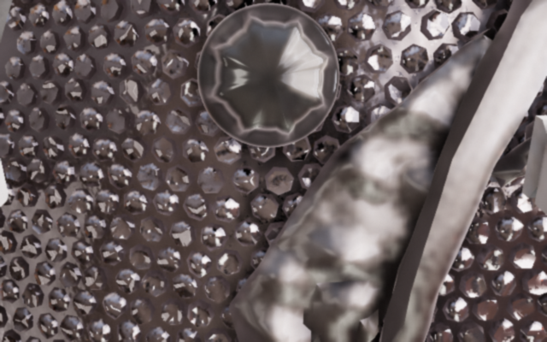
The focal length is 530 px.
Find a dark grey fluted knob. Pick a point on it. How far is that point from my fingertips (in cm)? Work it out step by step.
Where the fingertips would meet: at (269, 158), depth ≈ 7.8 cm
Dark grey fluted knob: at (258, 73), depth ≈ 15.1 cm
Forward = object depth - fingertip depth = 15.1 - 7.8 = 7.3 cm
Right of the fingertips ≈ -0.4 cm
Down from the fingertips ≈ -2.6 cm
Straight-line distance = √(forward² + right² + down²) = √(7.3² + (-0.4)² + (-2.6)²) = 7.8 cm
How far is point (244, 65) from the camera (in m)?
0.151
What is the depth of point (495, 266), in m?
0.199
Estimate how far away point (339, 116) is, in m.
0.189
